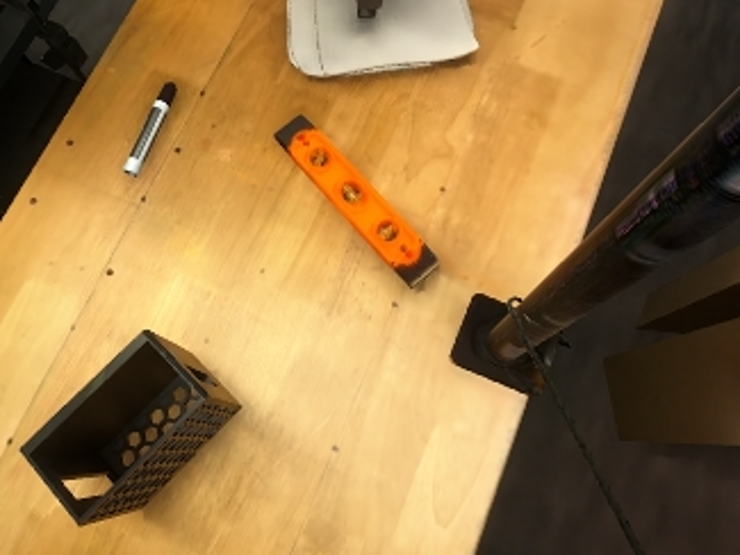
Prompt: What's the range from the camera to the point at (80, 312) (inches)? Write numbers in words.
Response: Twenty-four inches

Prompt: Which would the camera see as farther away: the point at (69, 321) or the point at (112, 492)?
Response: The point at (69, 321)

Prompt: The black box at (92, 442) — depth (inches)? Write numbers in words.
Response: Twenty-one inches

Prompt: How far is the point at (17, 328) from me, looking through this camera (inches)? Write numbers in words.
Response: Twenty-four inches

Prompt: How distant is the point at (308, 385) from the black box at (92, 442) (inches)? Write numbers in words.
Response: Eight inches

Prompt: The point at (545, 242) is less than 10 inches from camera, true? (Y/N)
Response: N

